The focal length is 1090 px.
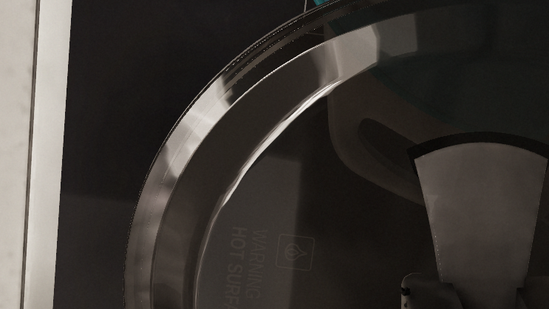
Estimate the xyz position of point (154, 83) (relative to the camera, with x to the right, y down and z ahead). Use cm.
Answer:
(-3.3, -2.0, 29.7)

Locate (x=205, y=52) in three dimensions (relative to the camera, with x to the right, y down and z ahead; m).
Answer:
(-0.019, -0.028, 0.294)

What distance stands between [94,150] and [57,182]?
15mm

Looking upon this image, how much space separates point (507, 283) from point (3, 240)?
0.195 metres

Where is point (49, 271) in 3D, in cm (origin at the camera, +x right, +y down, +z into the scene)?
(-6.6, 3.4, 31.5)

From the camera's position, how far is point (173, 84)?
0.297 m

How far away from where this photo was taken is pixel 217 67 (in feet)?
0.969

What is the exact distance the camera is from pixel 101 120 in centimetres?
30.1

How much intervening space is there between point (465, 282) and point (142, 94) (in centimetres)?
15.6

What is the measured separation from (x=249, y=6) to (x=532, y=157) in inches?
5.61

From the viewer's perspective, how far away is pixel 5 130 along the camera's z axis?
0.308m

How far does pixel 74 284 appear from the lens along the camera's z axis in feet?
1.036

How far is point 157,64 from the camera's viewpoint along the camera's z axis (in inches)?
11.64

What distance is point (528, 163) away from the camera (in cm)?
16.0

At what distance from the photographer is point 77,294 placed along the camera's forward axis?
31.7 centimetres

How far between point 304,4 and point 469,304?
145 mm

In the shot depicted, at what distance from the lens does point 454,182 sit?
160 millimetres

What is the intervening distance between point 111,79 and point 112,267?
56mm
